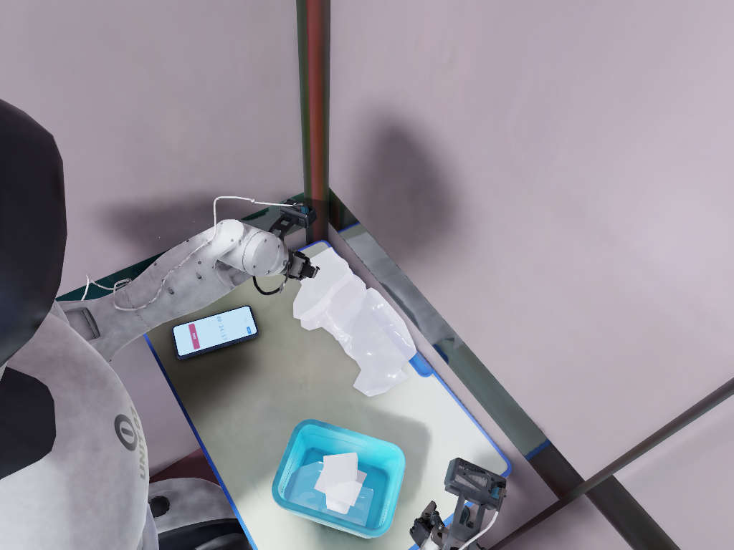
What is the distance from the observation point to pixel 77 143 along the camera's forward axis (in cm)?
74.4

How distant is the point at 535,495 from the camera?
93.8 centimetres

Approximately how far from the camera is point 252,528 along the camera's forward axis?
866mm

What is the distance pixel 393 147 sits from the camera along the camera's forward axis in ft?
2.746

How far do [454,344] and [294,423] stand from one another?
330 millimetres

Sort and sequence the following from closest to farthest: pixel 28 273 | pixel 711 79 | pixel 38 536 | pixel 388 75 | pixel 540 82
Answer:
pixel 28 273
pixel 38 536
pixel 711 79
pixel 540 82
pixel 388 75

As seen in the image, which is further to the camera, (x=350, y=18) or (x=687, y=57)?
(x=350, y=18)

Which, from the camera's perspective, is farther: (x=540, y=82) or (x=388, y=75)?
(x=388, y=75)

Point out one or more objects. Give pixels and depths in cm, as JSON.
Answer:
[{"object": "teal plastic bin", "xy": [385, 464], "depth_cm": 91.2}, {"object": "smartphone", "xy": [244, 326], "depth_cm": 108.4}]

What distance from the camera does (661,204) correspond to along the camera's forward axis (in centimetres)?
48.6

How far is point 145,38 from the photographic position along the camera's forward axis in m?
0.699

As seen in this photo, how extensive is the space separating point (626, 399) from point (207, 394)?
2.370 ft

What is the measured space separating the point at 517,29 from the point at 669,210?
0.771ft

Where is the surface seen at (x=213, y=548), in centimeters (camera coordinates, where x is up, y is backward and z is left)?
(-68.8, -132.2, 38.5)

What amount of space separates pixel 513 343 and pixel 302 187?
0.550 meters

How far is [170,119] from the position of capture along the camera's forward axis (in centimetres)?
80.5

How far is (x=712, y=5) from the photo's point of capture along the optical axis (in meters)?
0.384

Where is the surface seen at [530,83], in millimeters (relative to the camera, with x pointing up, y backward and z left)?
(202, -553, -172)
